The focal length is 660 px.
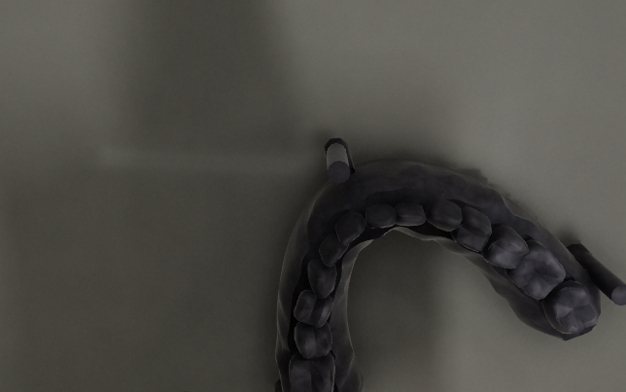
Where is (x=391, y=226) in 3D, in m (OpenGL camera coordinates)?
(0.016, -0.006, -0.138)

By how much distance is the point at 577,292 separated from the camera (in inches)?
5.45

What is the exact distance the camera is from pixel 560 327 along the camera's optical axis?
0.459ft

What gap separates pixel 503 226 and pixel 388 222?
2.6 cm

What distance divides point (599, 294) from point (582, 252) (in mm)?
13

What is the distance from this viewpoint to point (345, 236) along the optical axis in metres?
0.135

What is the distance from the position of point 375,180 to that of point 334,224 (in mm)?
13

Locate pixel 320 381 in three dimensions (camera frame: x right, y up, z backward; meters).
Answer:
(0.002, -0.041, -0.145)

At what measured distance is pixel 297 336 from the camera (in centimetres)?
14.1

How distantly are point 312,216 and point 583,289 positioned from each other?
0.193 feet

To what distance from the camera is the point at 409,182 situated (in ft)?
0.457

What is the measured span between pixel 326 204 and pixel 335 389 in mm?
43

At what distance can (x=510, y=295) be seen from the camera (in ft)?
0.488

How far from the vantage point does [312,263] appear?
14.0 cm

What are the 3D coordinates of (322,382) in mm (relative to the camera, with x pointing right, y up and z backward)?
(2, -41, -144)

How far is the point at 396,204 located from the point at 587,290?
44 mm

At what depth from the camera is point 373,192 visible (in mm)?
139

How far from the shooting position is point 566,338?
0.479 ft
